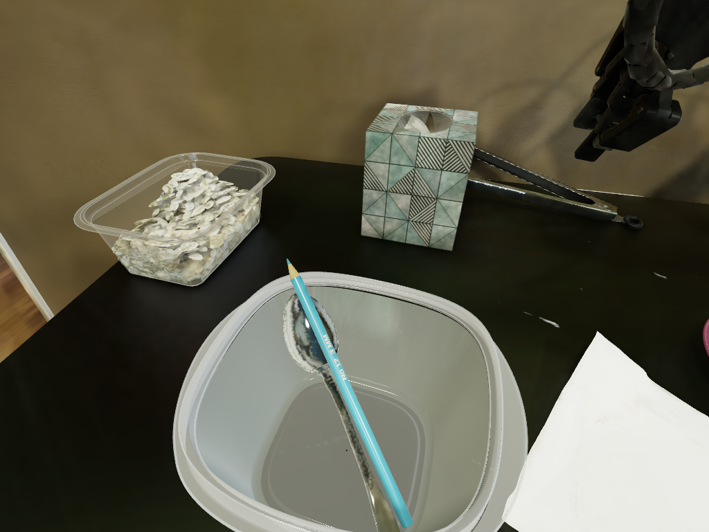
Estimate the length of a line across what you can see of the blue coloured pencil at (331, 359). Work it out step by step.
Actual size ≈ 17.3 cm
Edge pixels: (286, 260), (408, 527)
Size in the image = √((408 − 286)² + (527 − 260)²) = 294 px
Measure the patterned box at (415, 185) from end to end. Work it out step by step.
Actual size ≈ 16.5 cm
Edge pixels: (410, 243), (423, 106)
Size in the image = √((423 − 410)² + (243 − 106)²) = 138 px
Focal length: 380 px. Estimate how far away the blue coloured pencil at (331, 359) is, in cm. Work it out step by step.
Depth = focal length × actual size / size in the image = 380 × 17.3 / 294 = 22.4 cm
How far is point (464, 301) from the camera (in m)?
0.375
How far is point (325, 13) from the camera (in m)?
0.517
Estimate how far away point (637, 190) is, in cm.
57.7
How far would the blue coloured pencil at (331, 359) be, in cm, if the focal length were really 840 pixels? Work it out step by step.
Depth = focal length × actual size / size in the image = 840 × 17.3 / 294 = 49.4 cm
